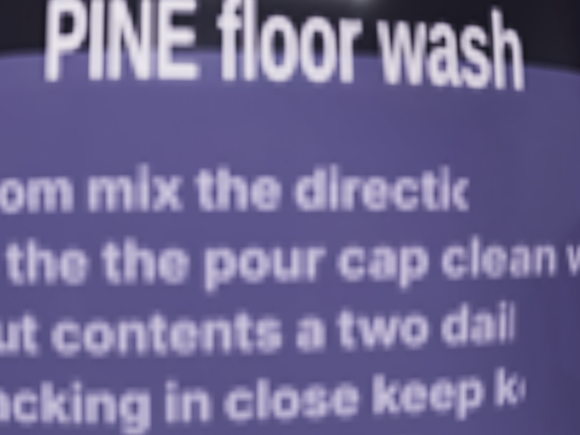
Prompt: distance camera pixel (152, 427)
(in cm)
Response: Approx. 3.6 cm.

Prompt: What depth would a depth sensor at the camera report for pixel (406, 368) (cm)?
Response: Approx. 3.7 cm.

Prompt: Tell me how far it is between pixel (247, 373) and pixel (149, 123). (in cm)
Response: Approx. 1.8 cm.

Prompt: What's the depth to pixel (247, 373) (cm)?
Response: Approx. 3.6 cm.

Prompt: What's the depth of pixel (149, 123) in this frame (cm)?
Response: Approx. 3.5 cm.

Prompt: Under 2.1 cm from the camera, pixel (513, 129)?
Response: No.

Prompt: How far is pixel (97, 144) from me, looking through this camera (cm)?
Response: Approx. 3.5 cm.

